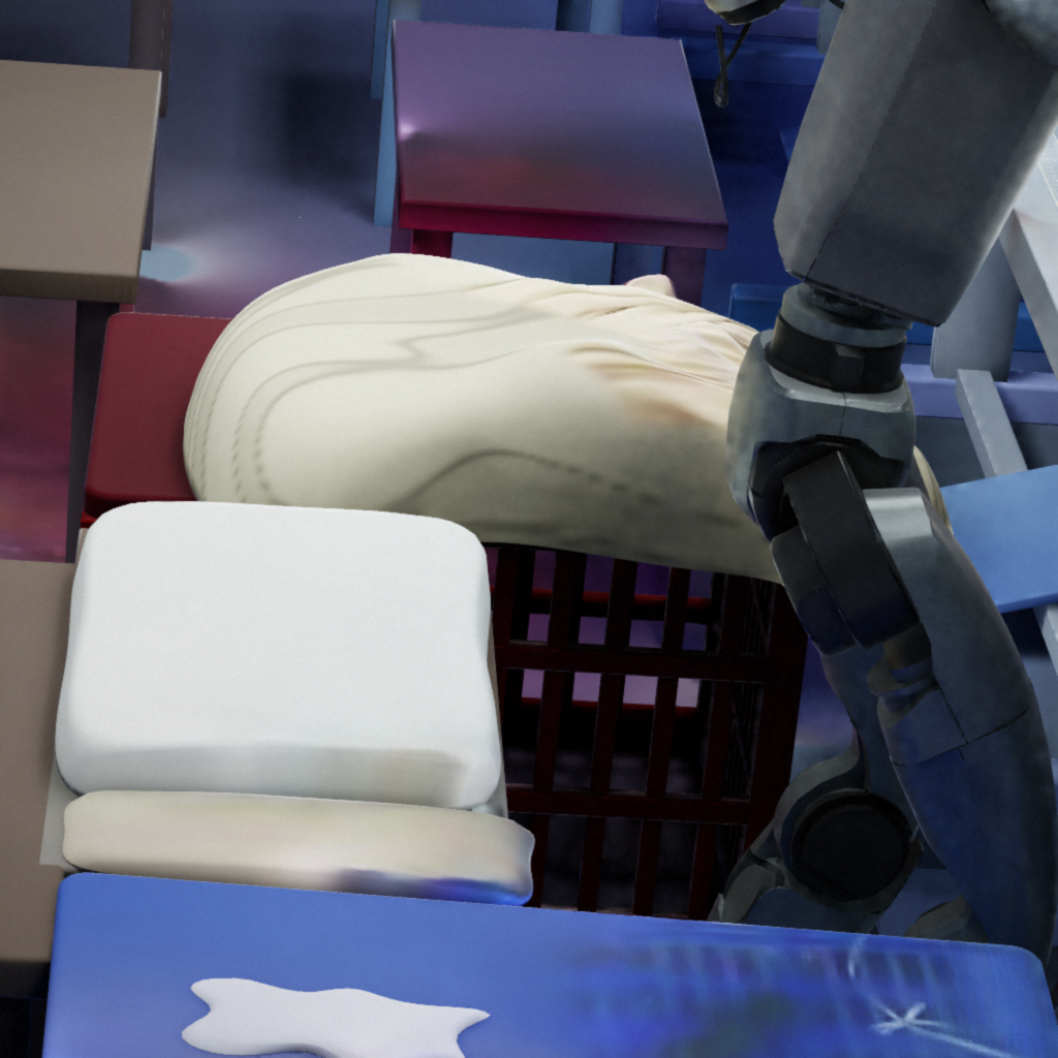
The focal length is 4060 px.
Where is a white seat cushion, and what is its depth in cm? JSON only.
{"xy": [161, 689], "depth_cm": 277.9}
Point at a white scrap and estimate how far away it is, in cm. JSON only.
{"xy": [228, 1031], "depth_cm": 244.4}
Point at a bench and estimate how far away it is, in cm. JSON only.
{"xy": [54, 838], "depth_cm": 266.6}
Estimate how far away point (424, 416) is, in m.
3.19
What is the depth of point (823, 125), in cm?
262.8
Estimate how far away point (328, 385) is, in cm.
320.9
